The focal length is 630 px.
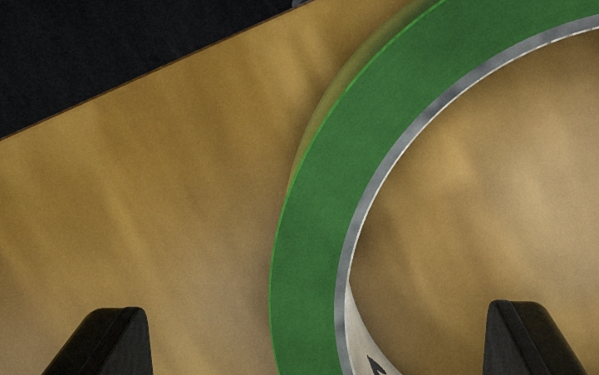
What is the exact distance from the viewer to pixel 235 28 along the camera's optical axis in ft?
2.66

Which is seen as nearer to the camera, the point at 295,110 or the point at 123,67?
the point at 295,110

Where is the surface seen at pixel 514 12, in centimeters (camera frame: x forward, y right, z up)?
(7.3, 2.5, 2.0)

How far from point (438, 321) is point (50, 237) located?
0.07 metres

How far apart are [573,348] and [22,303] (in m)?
0.10

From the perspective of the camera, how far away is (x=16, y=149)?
10.7 centimetres

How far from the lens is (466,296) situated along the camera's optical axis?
11.1 cm

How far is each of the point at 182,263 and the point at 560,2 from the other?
0.241 ft

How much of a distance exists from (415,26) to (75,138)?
6.1 centimetres

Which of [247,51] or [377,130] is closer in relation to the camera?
[377,130]

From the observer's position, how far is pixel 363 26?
98 mm

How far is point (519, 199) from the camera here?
0.344ft

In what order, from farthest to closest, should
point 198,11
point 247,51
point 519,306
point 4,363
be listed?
1. point 198,11
2. point 4,363
3. point 247,51
4. point 519,306

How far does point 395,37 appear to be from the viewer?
0.07 meters

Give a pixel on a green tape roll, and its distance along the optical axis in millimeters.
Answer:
(439, 66), 75 millimeters

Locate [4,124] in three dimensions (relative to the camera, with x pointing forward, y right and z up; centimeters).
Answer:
(86.7, -39.1, 8.4)

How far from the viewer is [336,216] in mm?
82

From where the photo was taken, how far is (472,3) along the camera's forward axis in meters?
0.07
